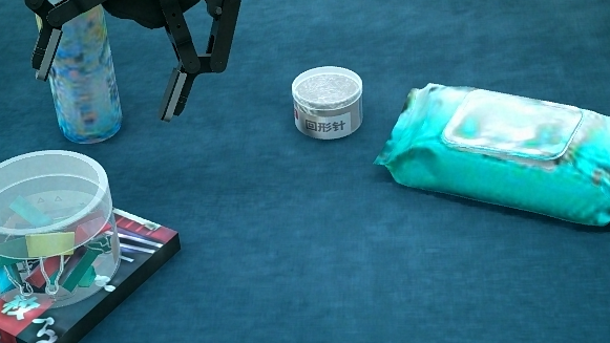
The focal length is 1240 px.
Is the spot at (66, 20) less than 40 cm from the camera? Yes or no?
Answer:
No.
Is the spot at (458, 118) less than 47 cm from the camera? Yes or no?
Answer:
No.
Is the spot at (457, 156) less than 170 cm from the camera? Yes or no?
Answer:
Yes.
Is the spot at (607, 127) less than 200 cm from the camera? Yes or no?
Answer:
Yes.
